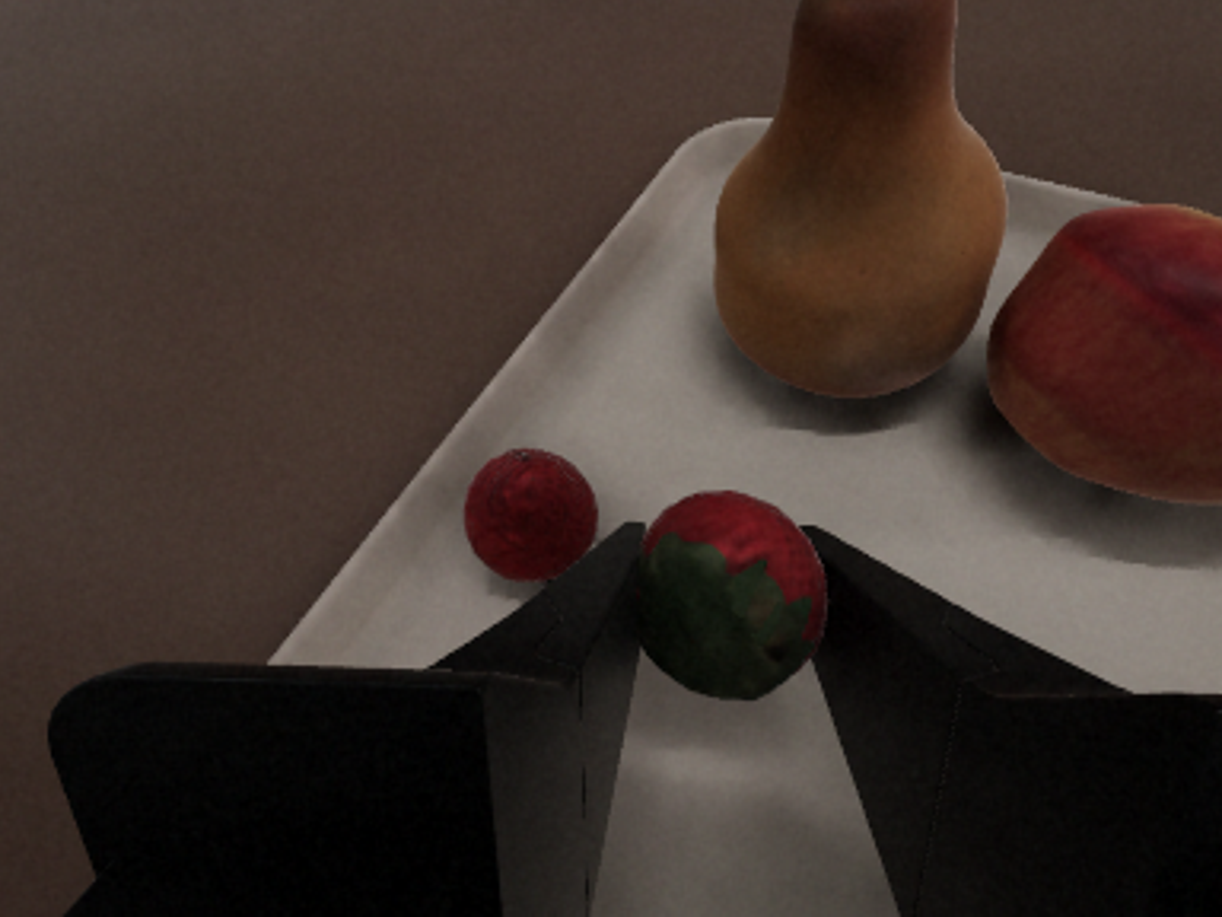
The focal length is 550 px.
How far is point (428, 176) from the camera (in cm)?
23.9
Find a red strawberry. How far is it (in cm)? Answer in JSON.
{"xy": [533, 533], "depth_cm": 11.9}
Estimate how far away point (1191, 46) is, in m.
0.251
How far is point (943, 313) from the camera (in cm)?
12.6
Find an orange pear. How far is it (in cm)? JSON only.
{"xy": [809, 243], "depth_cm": 12.3}
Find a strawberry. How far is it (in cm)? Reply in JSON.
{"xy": [714, 593], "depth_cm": 7.8}
